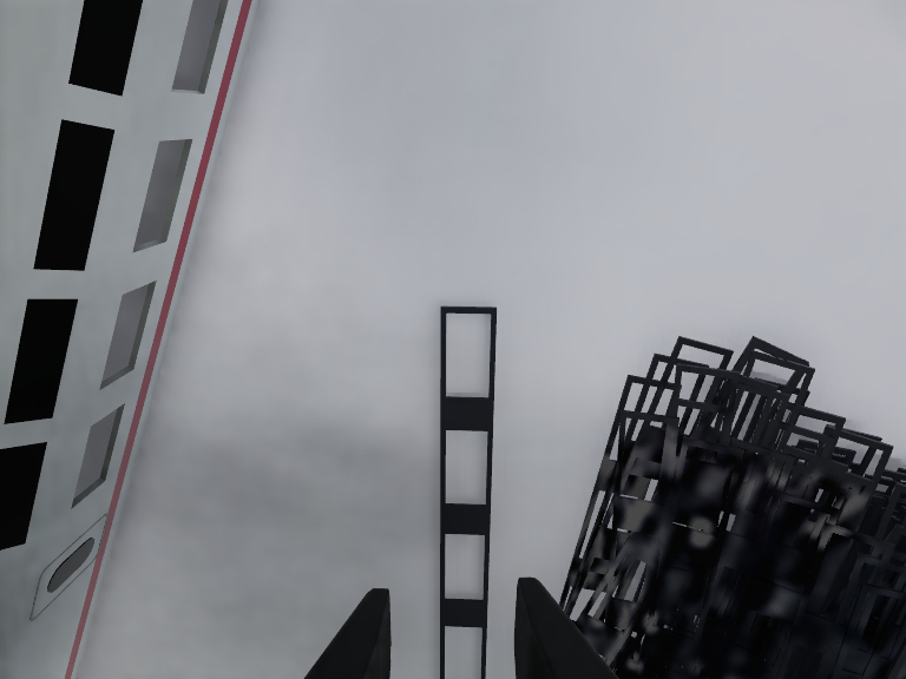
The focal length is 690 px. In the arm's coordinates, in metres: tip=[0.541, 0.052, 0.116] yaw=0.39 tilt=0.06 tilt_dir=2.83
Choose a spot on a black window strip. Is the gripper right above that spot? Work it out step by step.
Black window strip: at (467, 515)
Where the gripper would land: (457, 529)
Offset right in the picture ≈ 0.002 m
Offset up in the picture ≈ 0.005 m
Picture right, in the arm's axes = (cos(yaw), sin(yaw)) = (cos(0.39), sin(0.39)) = (0.925, 0.380)
Picture up, in the arm's axes = (-sin(yaw), cos(yaw)) = (-0.380, 0.925)
Move = offset right × picture right + offset up × picture up = 0.002 × (0.925, 0.380) + 0.005 × (-0.380, 0.925) = (0.000, 0.005) m
New position = tip + move = (0.541, 0.052) + (0.000, 0.005) = (0.541, 0.057) m
Distance to move = √(0.000² + 0.005²) = 0.005 m
Lined up (within 0.02 m)? 0.005 < 0.02, so yes
